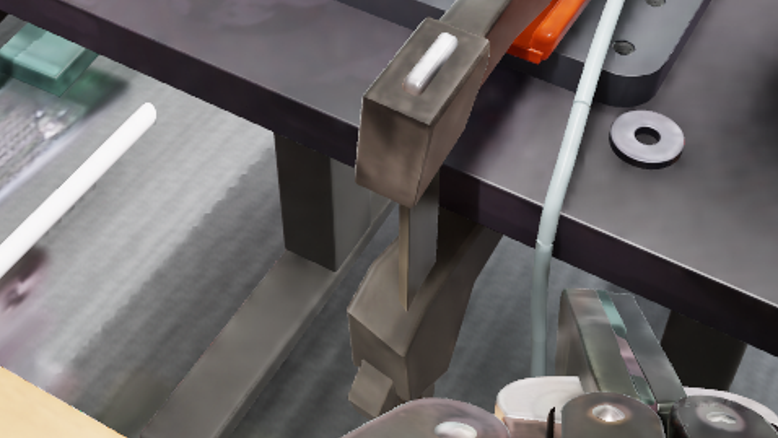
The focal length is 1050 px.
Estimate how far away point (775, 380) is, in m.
1.193
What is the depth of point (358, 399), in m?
0.311
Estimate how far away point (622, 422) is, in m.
0.119
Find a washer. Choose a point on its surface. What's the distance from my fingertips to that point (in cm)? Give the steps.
Where the fingertips would meet: pixel (588, 353), depth ≈ 16.8 cm
Washer: pixel (627, 134), depth ≈ 28.7 cm
Forward = object depth - fingertip depth = 28.7 - 16.8 = 11.9 cm
Right of the fingertips ≈ 3.2 cm
Down from the fingertips ≈ -2.9 cm
Total distance = √(forward² + right² + down²) = √(11.9² + 3.2² + (-2.9)²) = 12.7 cm
